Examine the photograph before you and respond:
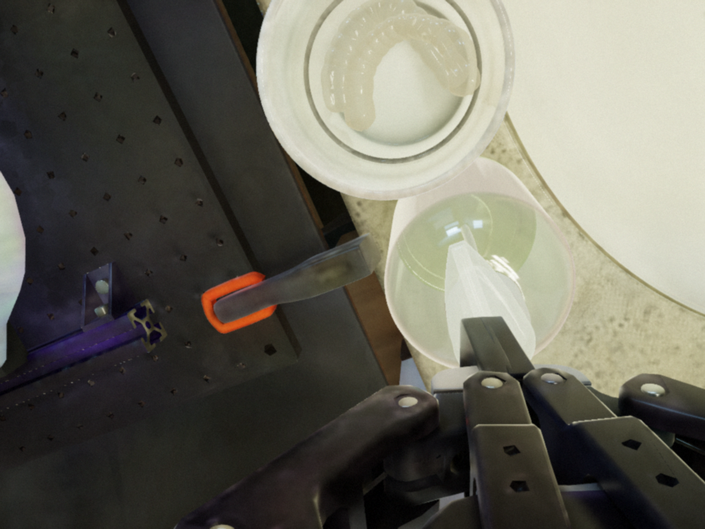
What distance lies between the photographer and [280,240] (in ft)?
1.169

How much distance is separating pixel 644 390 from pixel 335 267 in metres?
0.204

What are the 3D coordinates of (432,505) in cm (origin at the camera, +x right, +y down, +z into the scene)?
(1.7, 5.0, 12.3)

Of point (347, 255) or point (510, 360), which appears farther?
point (347, 255)

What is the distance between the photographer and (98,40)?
1.059ft

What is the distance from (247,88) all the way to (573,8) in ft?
0.758

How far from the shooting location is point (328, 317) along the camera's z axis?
36.7 cm

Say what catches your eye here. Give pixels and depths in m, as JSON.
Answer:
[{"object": "dental retainer", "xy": [448, 39], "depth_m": 0.255}]

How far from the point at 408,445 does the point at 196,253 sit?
0.854 ft

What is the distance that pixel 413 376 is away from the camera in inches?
42.80

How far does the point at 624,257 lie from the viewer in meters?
0.366

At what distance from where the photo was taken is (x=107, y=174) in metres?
0.345

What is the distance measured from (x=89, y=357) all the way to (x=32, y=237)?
0.268ft

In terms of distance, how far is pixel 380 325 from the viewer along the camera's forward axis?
1.241 metres

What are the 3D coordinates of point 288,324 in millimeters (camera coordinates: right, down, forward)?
(-40, 38, 369)

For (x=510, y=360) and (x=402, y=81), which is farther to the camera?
(x=402, y=81)

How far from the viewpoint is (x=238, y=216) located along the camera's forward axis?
0.355 metres

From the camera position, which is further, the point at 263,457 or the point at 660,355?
the point at 263,457
